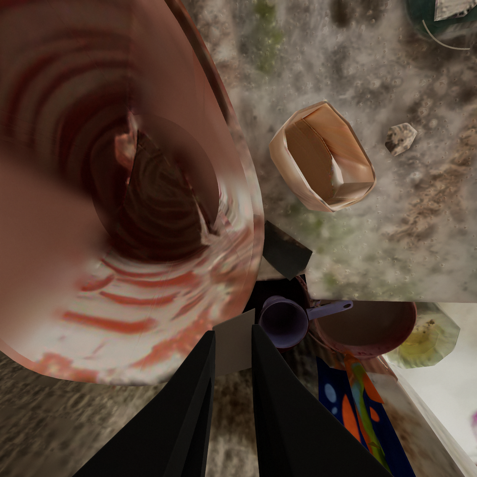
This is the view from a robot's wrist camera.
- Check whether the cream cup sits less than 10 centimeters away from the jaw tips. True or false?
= False.
